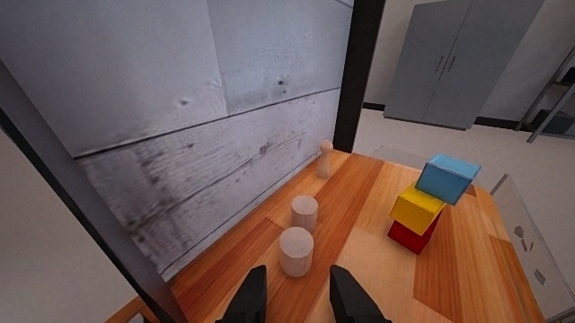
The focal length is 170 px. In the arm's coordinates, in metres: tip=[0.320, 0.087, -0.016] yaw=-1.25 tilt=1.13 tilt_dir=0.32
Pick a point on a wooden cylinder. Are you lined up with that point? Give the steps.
Wooden cylinder: at (298, 237)
Spot straight below the gripper: (296, 299)
Gap right in the image ≈ 0.003 m
Gap up in the image ≈ 0.034 m
Image right, in the arm's axes = (cos(yaw), sin(yaw)) = (cos(-1.25), sin(-1.25)) = (0.315, -0.949)
Image up, in the arm's axes = (-sin(yaw), cos(yaw)) = (0.949, 0.315)
Move = gap right × image right + gap up × image up = 0.003 × (0.315, -0.949) + 0.034 × (0.949, 0.315) = (0.033, 0.008) m
Target = tip + move = (0.320, 0.087) + (0.033, 0.008) = (0.353, 0.095) m
Distance to move = √(0.033² + 0.008²) = 0.034 m
Lined up (within 0.02 m)? 0.034 ≥ 0.02, so no
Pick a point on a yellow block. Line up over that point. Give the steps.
Yellow block: at (419, 219)
Spot straight below the gripper: (296, 299)
Gap right in the image ≈ 0.106 m
Gap up in the image ≈ 0.040 m
Image right, in the arm's axes = (cos(yaw), sin(yaw)) = (cos(-1.25), sin(-1.25)) = (0.315, -0.949)
Image up, in the arm's axes = (-sin(yaw), cos(yaw)) = (0.949, 0.315)
Move = gap right × image right + gap up × image up = 0.106 × (0.315, -0.949) + 0.040 × (0.949, 0.315) = (0.071, -0.088) m
Target = tip + move = (0.320, 0.087) + (0.071, -0.088) = (0.391, -0.001) m
Distance to move = √(0.071² + (-0.088)²) = 0.113 m
Lined up already (within 0.02 m)? 0.113 ≥ 0.02, so no
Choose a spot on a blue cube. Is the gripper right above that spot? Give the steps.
Blue cube: at (442, 185)
Spot straight below the gripper: (296, 299)
Gap right in the image ≈ 0.123 m
Gap up in the image ≈ 0.052 m
Image right, in the arm's axes = (cos(yaw), sin(yaw)) = (cos(-1.25), sin(-1.25)) = (0.315, -0.949)
Image up, in the arm's axes = (-sin(yaw), cos(yaw)) = (0.949, 0.315)
Move = gap right × image right + gap up × image up = 0.123 × (0.315, -0.949) + 0.052 × (0.949, 0.315) = (0.088, -0.100) m
Target = tip + move = (0.320, 0.087) + (0.088, -0.100) = (0.408, -0.013) m
Distance to move = √(0.088² + (-0.100)²) = 0.133 m
Lined up (within 0.02 m)? 0.133 ≥ 0.02, so no
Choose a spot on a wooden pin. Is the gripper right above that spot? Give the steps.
Wooden pin: at (326, 145)
Spot straight below the gripper: (296, 299)
Gap right in the image ≈ 0.049 m
Gap up in the image ≈ 0.162 m
Image right, in the arm's axes = (cos(yaw), sin(yaw)) = (cos(-1.25), sin(-1.25)) = (0.315, -0.949)
Image up, in the arm's axes = (-sin(yaw), cos(yaw)) = (0.949, 0.315)
Move = gap right × image right + gap up × image up = 0.049 × (0.315, -0.949) + 0.162 × (0.949, 0.315) = (0.169, 0.005) m
Target = tip + move = (0.320, 0.087) + (0.169, 0.005) = (0.489, 0.092) m
Distance to move = √(0.169² + 0.005²) = 0.169 m
Lined up (within 0.02 m)? 0.169 ≥ 0.02, so no
